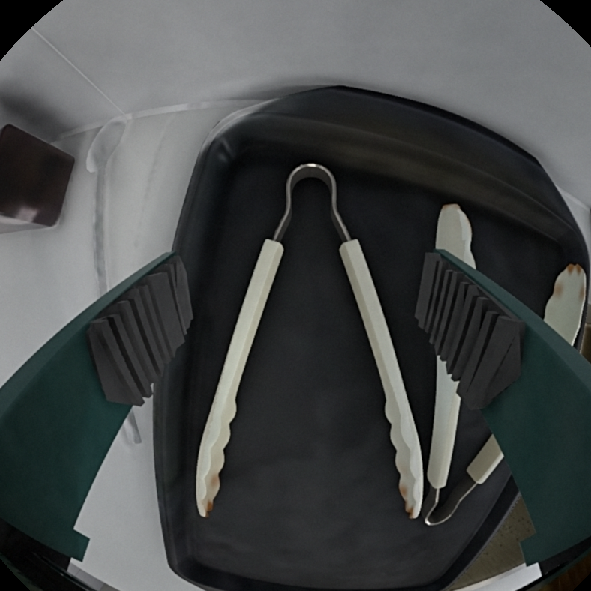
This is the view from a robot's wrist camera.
For my depth test, please say which of point (460, 116) and point (139, 517) is the farther object.
point (139, 517)
Please report the distance between the lens and the dark brown box at (40, 182). Measure in cm. Leave out the unit.
11.9
Is the clear plastic spoon at (96, 156) out past 7 cm from the camera? Yes or no?
Yes
Could you check if point (474, 65) is closer to the camera than 3 cm? Yes or no?
No
Let me check the distance from point (283, 346) to the clear plastic spoon at (96, 156). Measure in cm. Leave out the unit.
19.2
